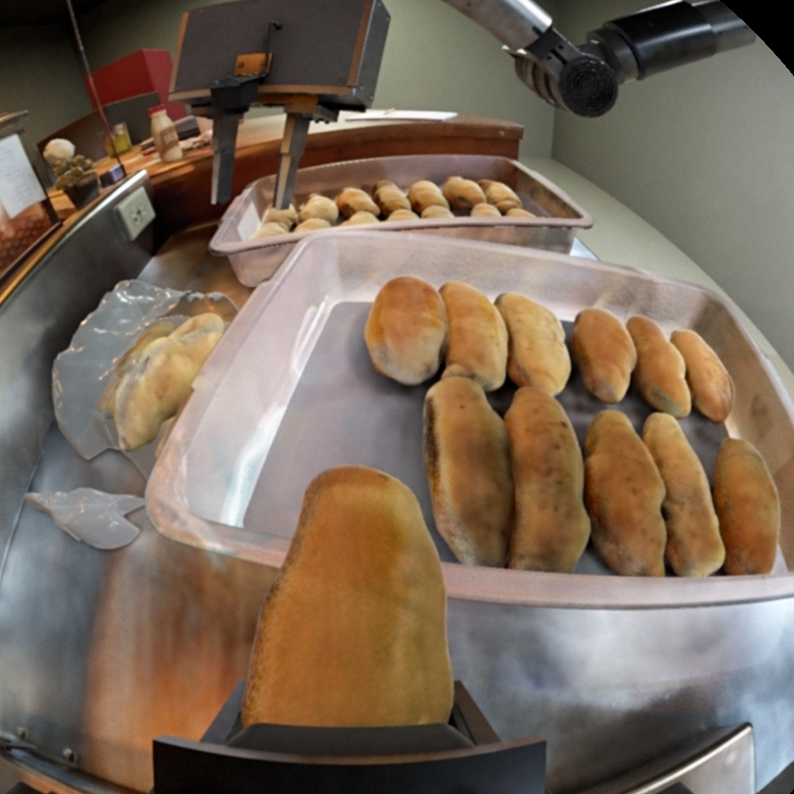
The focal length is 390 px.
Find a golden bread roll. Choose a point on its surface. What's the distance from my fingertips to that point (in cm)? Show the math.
Where the fingertips would meet: pixel (350, 707), depth ≈ 9.9 cm
Golden bread roll: pixel (468, 473), depth ≈ 23.9 cm
Forward = object depth - fingertip depth = 23.9 - 9.9 = 14.0 cm
Right of the fingertips ≈ 7.5 cm
Down from the fingertips ≈ -5.8 cm
Straight-line distance = √(forward² + right² + down²) = √(14.0² + 7.5² + (-5.8)²) = 16.9 cm
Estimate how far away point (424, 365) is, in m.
0.324
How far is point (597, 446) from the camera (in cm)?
25.1
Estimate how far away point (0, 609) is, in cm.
24.6
